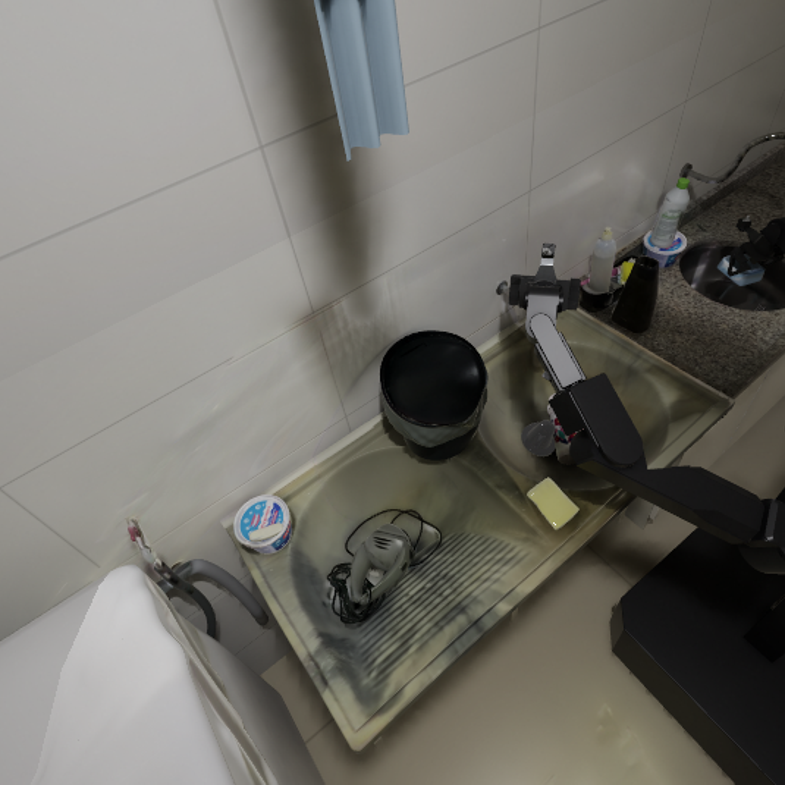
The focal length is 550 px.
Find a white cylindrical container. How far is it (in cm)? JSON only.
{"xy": [658, 238], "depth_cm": 165.0}
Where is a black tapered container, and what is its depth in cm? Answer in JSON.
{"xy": [641, 308], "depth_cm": 149.0}
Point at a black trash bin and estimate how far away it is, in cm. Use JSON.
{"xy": [429, 411], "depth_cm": 117.3}
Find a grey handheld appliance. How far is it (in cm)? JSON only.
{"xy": [391, 549], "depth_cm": 128.4}
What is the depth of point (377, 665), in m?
1.07
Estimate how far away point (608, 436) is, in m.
0.97
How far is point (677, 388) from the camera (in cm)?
139.8
